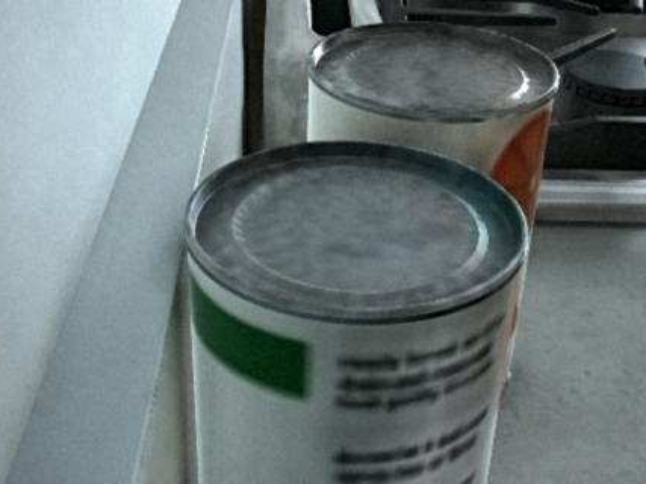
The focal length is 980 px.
So how far away from us is the food can seen at (380,350) in this picture? (in meters)
=> 0.185 metres
So how far away from us is the surface at (421,220) in this picture? (in meters)
=> 0.215 metres
So how far away from us is the surface at (406,422) in this picture? (in meters)
=> 0.196 metres
So how far away from us is the surface at (368,276) in this picture? (in meters)
=> 0.195 metres
So how far away from us is the surface at (460,227) in this picture? (in meters)
=> 0.213 metres
